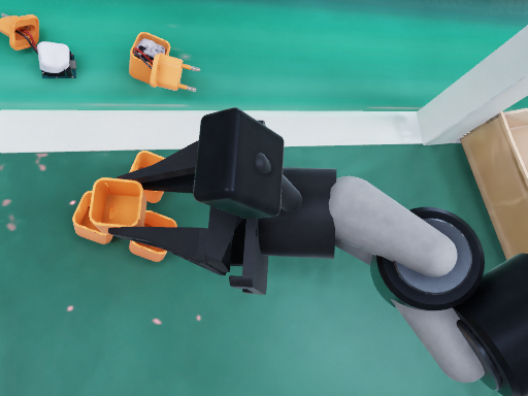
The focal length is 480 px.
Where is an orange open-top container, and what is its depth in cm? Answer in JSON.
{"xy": [110, 189], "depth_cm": 33.4}
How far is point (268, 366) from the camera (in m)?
0.424
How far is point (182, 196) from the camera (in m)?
0.449
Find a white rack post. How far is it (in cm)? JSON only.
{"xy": [502, 66], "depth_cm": 44.5}
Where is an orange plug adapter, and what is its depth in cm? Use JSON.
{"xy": [150, 50], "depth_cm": 45.8}
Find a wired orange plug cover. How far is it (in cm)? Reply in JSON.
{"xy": [10, 27], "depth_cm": 42.3}
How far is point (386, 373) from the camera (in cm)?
45.5
